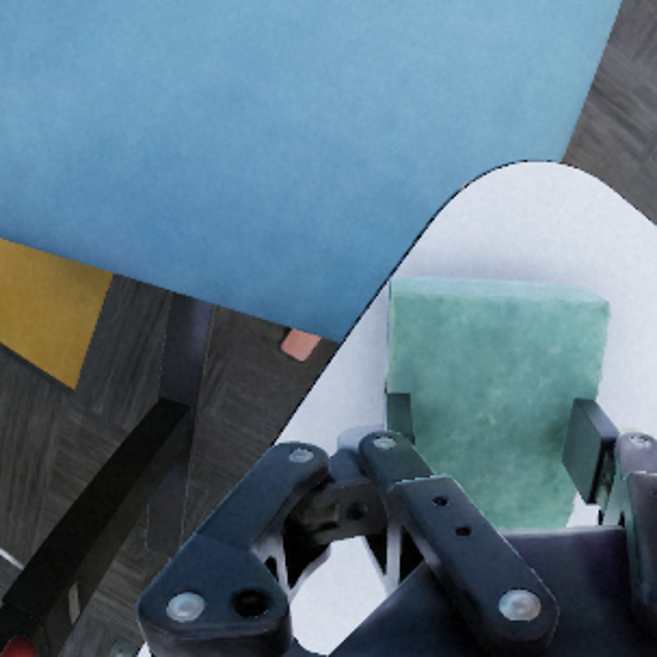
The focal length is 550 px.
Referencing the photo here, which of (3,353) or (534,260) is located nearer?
(534,260)

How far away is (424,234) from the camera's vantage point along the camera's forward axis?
0.17m

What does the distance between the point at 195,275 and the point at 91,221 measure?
0.09 meters

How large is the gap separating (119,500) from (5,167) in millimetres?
386

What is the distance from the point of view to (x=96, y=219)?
1.189 ft

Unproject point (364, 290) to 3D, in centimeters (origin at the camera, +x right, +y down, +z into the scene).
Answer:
(2.3, -2.5, 35.5)

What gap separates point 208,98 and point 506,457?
11.08 inches

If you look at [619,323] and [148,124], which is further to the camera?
[148,124]

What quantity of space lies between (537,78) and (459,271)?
215 mm

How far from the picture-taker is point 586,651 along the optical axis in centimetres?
6.1

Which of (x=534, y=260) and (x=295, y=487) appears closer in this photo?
(x=295, y=487)

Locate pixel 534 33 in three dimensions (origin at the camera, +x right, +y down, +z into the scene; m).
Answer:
(0.121, -0.187, 0.291)

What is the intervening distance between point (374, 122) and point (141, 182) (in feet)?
0.51

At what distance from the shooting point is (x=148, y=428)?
72.2 cm

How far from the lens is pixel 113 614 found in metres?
1.13

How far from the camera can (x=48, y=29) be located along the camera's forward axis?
0.32m

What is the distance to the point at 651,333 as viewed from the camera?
0.16 m

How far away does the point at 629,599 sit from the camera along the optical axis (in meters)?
0.07

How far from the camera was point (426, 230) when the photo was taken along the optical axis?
0.16 m

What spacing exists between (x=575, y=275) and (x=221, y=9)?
0.27 metres

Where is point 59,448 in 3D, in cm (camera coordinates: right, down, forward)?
(-53.9, 22.4, 98.5)

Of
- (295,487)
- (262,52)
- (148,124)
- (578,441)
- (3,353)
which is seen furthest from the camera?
(3,353)

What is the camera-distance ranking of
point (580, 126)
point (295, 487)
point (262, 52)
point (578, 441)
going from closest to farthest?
point (295, 487) < point (578, 441) < point (262, 52) < point (580, 126)
